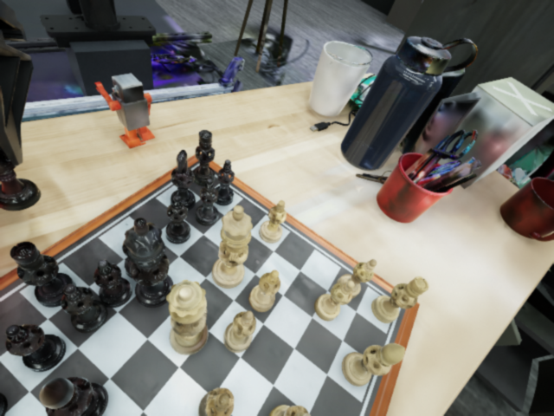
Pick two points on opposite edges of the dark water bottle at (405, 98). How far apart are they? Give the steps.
Physical size ≈ 9.0 cm
Edge pixels: (377, 73), (422, 112)
Apparent size = √((422 - 377)² + (112 - 73)²) = 60 px
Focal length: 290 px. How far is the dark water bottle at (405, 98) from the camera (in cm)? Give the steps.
Distance = focal length × physical size / apparent size = 290 × 9.0 / 60 = 43.5 cm
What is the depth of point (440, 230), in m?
0.491
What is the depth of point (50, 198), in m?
0.355
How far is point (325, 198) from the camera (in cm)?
47.1
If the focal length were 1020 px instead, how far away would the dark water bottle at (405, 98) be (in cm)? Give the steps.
Distance = focal length × physical size / apparent size = 1020 × 9.0 / 60 = 153.0 cm
